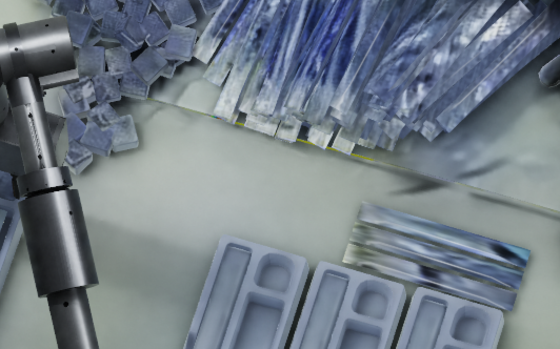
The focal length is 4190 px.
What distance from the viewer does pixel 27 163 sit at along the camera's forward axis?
398.7 cm

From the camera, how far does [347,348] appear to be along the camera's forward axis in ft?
14.047

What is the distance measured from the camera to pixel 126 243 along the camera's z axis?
4325 mm

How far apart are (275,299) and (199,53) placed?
11.09 inches

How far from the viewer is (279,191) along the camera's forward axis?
171.25 inches

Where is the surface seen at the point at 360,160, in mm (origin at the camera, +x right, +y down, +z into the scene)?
(84, -15, 4365)

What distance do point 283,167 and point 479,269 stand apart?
232 millimetres

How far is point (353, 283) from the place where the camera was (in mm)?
4283

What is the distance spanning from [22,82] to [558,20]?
2.137 feet

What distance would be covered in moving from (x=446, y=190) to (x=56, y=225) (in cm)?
54.9

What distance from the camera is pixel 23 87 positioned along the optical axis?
3.989m

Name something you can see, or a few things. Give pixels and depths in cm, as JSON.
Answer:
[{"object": "pale blue tray", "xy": [463, 329], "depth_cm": 428.8}]

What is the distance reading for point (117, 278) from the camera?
4.310 meters

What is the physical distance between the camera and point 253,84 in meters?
4.356

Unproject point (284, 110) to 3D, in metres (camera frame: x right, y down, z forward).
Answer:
(0.005, -0.066, 4.343)
